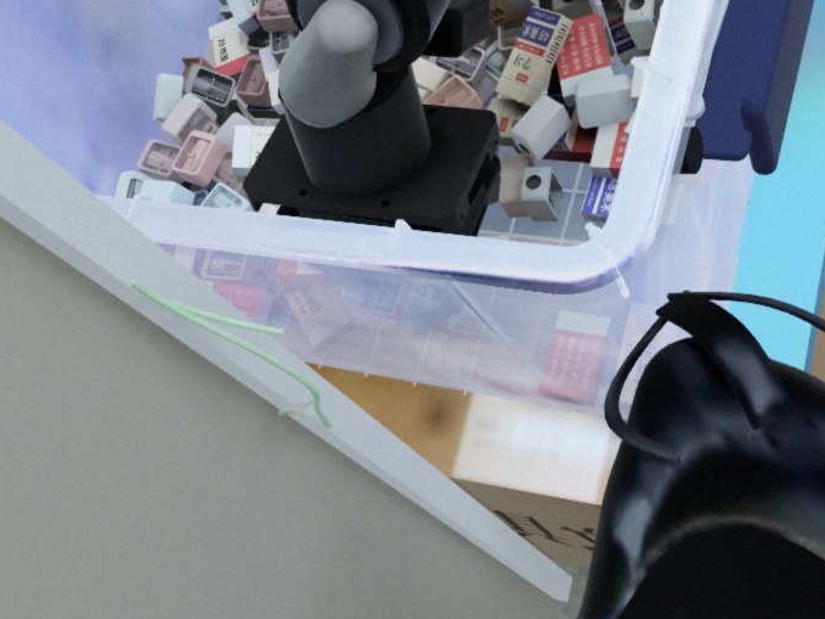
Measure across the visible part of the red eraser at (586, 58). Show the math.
Real size ≈ 2.8 cm
Opposite edges: (556, 65), (609, 54)
Apparent size = √((609 - 556)² + (65 - 54)²) = 54 px
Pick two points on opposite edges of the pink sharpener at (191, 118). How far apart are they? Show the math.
Real size ≈ 3.0 cm
Opposite edges: (173, 142), (204, 102)
Apparent size = √((204 - 173)² + (142 - 102)²) = 51 px
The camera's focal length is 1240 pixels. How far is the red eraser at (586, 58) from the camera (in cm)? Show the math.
Depth = focal length × real size / apparent size = 1240 × 2.8 / 54 = 64.3 cm
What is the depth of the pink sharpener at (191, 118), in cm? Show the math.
Depth = focal length × real size / apparent size = 1240 × 3.0 / 51 = 72.9 cm
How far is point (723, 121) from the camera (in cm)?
43.0
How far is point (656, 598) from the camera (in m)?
0.338
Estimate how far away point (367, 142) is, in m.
0.509
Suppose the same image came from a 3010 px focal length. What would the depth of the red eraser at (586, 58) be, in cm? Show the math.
Depth = focal length × real size / apparent size = 3010 × 2.8 / 54 = 156.1 cm
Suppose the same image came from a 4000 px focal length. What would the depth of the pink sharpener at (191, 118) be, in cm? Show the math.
Depth = focal length × real size / apparent size = 4000 × 3.0 / 51 = 235.3 cm
